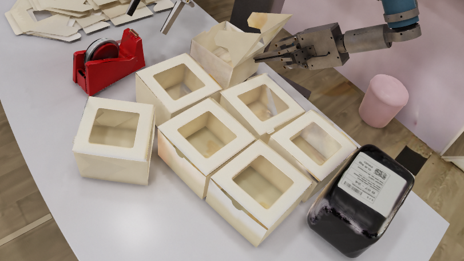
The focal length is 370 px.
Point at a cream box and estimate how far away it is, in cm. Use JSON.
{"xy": [277, 184], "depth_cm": 61.3}
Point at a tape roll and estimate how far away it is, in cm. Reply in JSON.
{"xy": [102, 47], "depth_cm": 70.7}
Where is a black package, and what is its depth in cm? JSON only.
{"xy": [384, 182], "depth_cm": 62.8}
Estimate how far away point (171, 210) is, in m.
0.609
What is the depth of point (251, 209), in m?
0.560
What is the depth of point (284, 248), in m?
0.614
